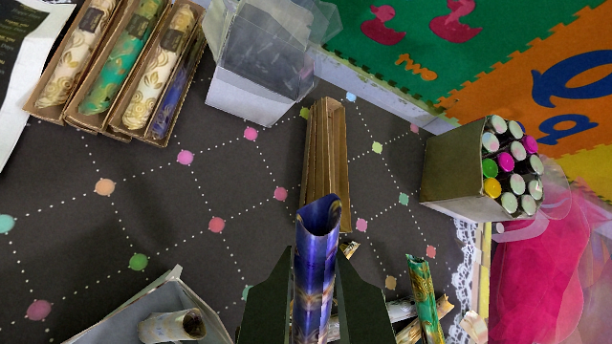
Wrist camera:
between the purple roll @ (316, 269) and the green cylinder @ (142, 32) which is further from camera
green cylinder
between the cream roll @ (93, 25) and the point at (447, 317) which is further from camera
point at (447, 317)
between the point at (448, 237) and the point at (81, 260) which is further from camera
point at (448, 237)
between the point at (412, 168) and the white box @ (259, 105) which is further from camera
point at (412, 168)
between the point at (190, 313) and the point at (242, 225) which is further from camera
point at (242, 225)
